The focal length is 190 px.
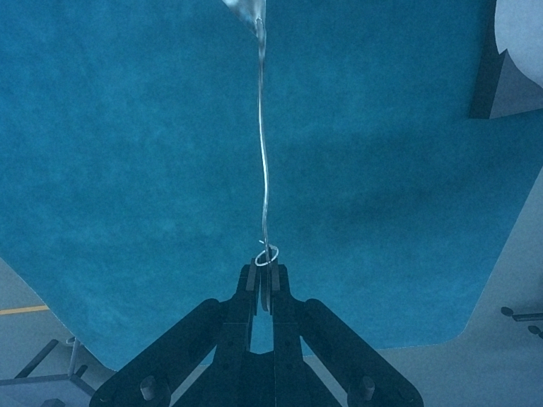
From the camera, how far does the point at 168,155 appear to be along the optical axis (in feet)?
0.674

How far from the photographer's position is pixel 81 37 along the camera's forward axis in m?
0.163

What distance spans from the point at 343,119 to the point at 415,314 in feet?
1.091

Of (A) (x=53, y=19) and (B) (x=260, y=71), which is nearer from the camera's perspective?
(B) (x=260, y=71)

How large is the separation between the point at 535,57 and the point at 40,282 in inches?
24.01

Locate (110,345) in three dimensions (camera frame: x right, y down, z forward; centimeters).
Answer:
(-30.6, 27.0, 36.5)

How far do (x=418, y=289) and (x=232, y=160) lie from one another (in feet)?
1.066

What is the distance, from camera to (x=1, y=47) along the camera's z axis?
0.167 meters

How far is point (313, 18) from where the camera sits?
0.155 m

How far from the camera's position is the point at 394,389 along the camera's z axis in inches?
2.97

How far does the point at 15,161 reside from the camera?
21.1cm

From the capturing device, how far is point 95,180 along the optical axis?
0.720 feet

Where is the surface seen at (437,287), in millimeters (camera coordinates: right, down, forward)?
(245, 124, 284)

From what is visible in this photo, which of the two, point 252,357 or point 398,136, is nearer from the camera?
point 252,357

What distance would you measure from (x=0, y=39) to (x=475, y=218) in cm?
51.0

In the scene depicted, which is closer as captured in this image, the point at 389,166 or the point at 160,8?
the point at 160,8

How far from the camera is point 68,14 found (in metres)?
0.156
